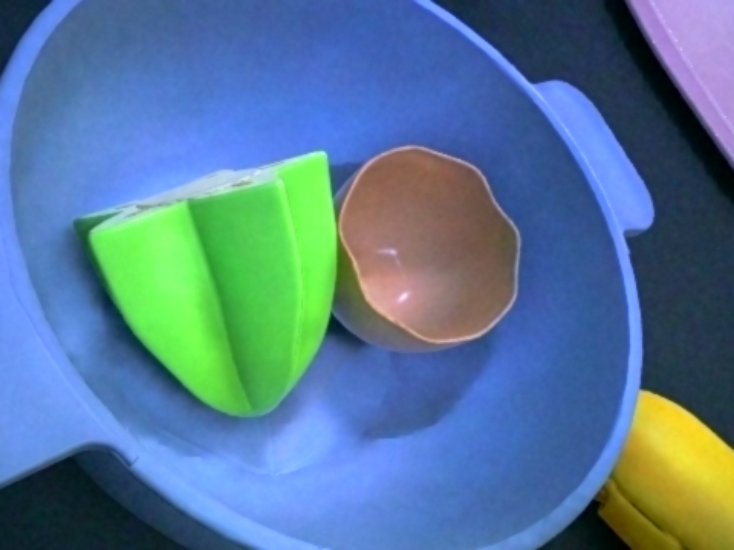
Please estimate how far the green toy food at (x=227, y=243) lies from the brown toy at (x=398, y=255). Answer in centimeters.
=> 6.8 centimeters.
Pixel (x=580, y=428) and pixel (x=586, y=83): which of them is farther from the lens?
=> Pixel (x=586, y=83).
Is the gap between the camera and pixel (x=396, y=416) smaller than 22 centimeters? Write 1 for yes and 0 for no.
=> 1
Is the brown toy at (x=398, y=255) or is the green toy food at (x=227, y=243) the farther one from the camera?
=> The brown toy.
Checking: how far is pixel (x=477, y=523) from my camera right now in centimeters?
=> 13.3 centimeters.
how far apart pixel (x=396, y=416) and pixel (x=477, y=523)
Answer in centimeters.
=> 4.2 centimeters.
